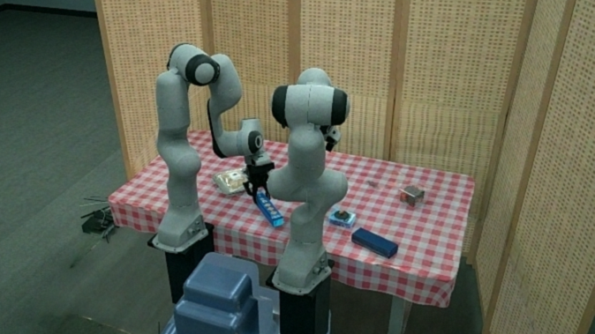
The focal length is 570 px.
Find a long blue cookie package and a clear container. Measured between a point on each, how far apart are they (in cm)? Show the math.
Long blue cookie package: pixel (273, 212), depth ≈ 221.2 cm
Clear container: pixel (419, 193), depth ≈ 227.8 cm
Gap in the image plane ≈ 59.1 cm
Depth gap = 227.8 - 221.2 = 6.6 cm
Total distance = √(gap in the image plane² + depth gap²) = √(59.1² + 6.6²) = 59.5 cm
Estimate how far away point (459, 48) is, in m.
2.541
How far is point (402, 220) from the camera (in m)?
2.226
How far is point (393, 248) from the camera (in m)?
2.026
